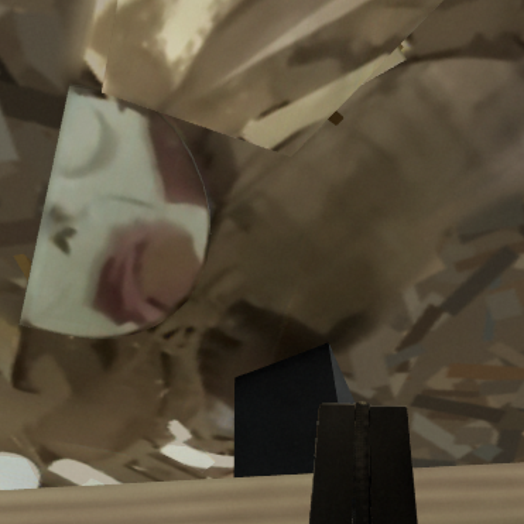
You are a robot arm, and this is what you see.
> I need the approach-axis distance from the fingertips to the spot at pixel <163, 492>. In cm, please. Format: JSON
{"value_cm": 2.0}
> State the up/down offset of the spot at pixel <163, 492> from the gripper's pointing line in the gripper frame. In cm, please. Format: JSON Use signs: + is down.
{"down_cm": 1.8}
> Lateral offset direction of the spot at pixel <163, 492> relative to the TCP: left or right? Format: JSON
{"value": "left"}
